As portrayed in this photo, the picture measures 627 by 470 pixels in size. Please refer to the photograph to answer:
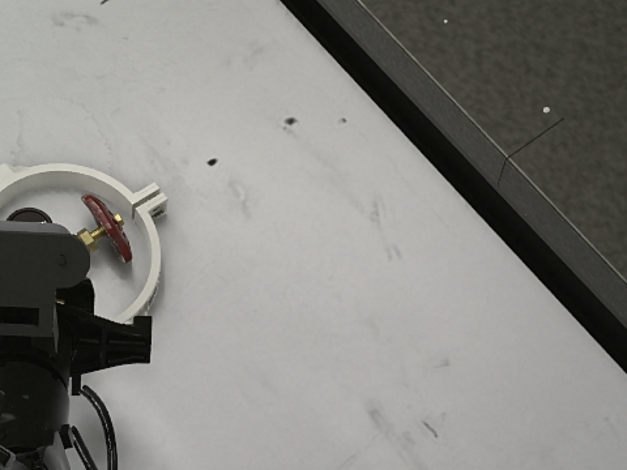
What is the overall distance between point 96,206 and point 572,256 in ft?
0.955

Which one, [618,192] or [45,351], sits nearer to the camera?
[45,351]

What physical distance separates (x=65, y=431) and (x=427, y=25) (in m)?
0.391

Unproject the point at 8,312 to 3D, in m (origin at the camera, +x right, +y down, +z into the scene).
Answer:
(-0.164, 0.042, 1.348)

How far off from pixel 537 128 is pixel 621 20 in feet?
0.328

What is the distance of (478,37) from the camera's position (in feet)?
5.083

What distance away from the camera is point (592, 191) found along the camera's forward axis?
1.504 metres

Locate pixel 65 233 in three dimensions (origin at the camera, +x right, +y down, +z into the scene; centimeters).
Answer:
(-13.2, -0.1, 133.3)

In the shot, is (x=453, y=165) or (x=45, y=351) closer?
(x=45, y=351)

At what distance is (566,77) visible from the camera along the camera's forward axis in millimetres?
1541

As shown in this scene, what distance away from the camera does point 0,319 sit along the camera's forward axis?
52.85 inches

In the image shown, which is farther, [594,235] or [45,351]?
[594,235]

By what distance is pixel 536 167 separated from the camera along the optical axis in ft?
4.949

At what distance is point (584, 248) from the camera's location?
149.3cm

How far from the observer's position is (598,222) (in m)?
1.494

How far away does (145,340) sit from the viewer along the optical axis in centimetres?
139.4

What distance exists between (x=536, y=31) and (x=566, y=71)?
1.29 inches

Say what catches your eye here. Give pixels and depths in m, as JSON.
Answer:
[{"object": "brass gate valve", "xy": [110, 227], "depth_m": 1.514}]
